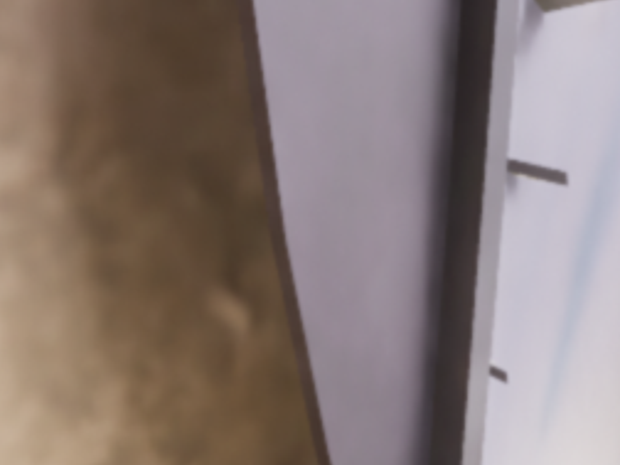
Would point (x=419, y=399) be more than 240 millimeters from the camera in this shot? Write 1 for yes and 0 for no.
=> 0
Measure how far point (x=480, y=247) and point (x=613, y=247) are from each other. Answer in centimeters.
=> 12.8 centimeters
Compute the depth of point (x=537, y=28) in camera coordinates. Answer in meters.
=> 0.151 meters
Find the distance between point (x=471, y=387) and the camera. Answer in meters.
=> 0.114 meters
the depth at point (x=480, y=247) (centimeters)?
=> 11.2 centimeters
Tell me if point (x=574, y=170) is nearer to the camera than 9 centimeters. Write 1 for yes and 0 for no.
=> 0
